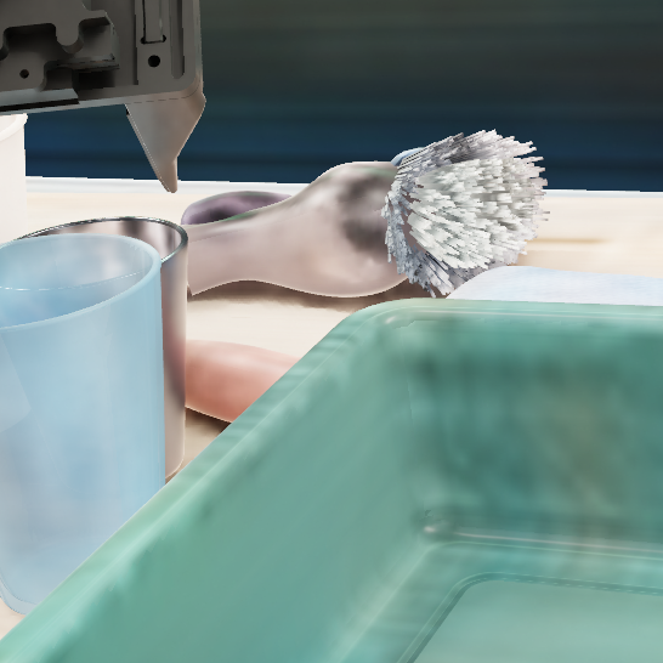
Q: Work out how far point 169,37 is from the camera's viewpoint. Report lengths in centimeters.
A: 54.1
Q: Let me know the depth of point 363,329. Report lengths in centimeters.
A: 59.1
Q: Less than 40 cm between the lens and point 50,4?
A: No.
